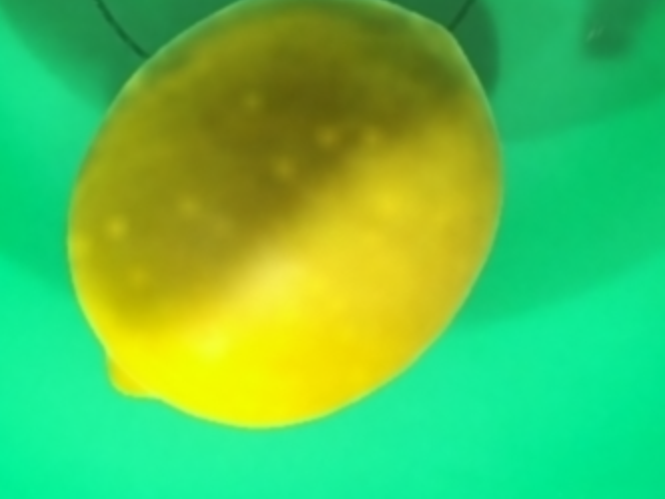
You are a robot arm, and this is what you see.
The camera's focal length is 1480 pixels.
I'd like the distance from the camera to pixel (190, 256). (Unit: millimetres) About 174 mm from the camera.
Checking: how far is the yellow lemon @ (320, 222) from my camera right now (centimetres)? Approximately 17.2 cm.
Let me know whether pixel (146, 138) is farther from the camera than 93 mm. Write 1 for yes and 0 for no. 1
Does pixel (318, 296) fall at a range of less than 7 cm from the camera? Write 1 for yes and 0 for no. 0
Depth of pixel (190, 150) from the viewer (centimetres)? 17.4 cm.
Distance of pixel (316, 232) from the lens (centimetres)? Pixel (316, 232) sits about 17.2 cm away.
